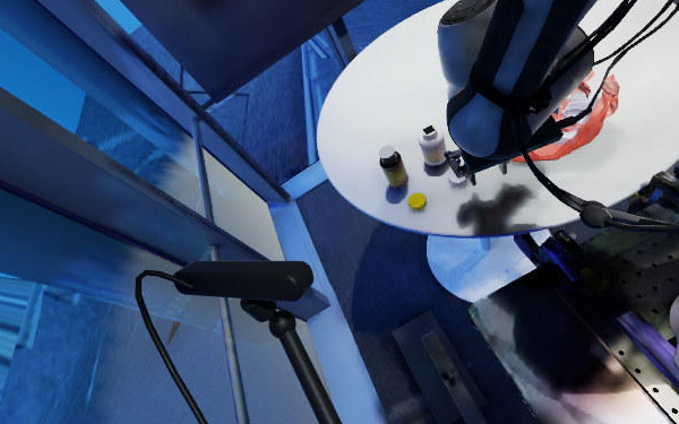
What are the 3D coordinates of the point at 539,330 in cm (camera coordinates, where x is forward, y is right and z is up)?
(52.8, 32.5, -19.3)

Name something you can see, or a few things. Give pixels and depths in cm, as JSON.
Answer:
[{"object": "dark bottle", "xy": [395, 176], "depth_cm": 72.9}, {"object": "white bottle", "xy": [435, 155], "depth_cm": 72.6}]

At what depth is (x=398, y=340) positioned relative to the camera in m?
1.62

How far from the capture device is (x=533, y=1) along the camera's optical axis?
9.32 inches

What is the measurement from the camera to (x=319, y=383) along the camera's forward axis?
367 millimetres

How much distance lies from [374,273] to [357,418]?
0.71 m

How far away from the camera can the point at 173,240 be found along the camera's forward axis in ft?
3.46

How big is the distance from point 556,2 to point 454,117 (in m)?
0.15

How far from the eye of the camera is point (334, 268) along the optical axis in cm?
197.0

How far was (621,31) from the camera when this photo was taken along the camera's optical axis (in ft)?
2.44

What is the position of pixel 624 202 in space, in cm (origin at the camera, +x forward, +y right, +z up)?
(150.7, 132.8, 4.3)

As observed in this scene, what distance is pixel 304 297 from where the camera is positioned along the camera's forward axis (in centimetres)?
166.5

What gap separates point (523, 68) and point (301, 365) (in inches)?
14.73

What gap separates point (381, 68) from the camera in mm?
1036

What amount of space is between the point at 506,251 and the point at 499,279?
150 mm

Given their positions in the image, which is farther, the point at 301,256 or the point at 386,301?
the point at 301,256

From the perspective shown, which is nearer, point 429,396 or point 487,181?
point 487,181

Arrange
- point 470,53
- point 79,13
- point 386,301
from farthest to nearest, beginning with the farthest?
1. point 386,301
2. point 79,13
3. point 470,53
